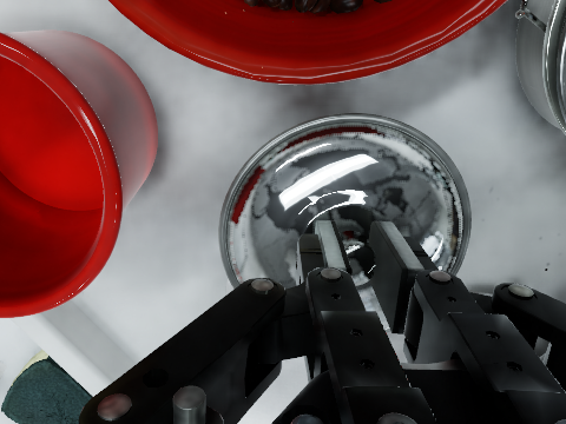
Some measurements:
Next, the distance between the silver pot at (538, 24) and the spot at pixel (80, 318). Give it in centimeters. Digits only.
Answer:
22.9
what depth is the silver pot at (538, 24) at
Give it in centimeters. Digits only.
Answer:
16.1
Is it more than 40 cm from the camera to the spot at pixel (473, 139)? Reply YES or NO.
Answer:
NO
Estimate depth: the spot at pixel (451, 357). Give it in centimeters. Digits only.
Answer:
10.2
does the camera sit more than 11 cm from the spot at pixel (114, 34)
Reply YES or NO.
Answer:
YES
